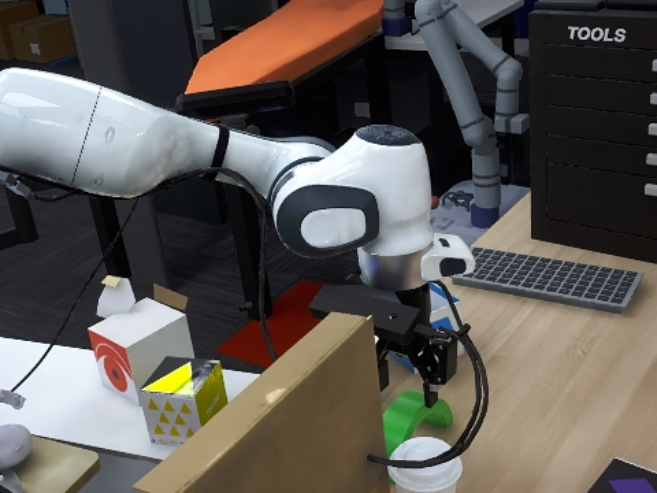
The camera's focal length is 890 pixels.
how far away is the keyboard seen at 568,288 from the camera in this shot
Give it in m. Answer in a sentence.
The keyboard seen at 568,288 has a depth from the camera of 1.45 m.
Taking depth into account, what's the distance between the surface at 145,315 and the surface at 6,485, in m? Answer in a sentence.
The segment joining the surface at 145,315 and the surface at 6,485 has a length of 0.55 m.
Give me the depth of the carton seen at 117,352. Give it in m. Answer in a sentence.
Along the camera's viewing axis, the carton seen at 117,352 is 1.74 m out.
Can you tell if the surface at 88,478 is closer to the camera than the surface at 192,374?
Yes.
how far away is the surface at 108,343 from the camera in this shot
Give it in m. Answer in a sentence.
The image puts the surface at 108,343 at a depth of 1.75 m.
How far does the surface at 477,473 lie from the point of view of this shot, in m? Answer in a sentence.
The surface at 477,473 appears at a camera distance of 1.11 m.
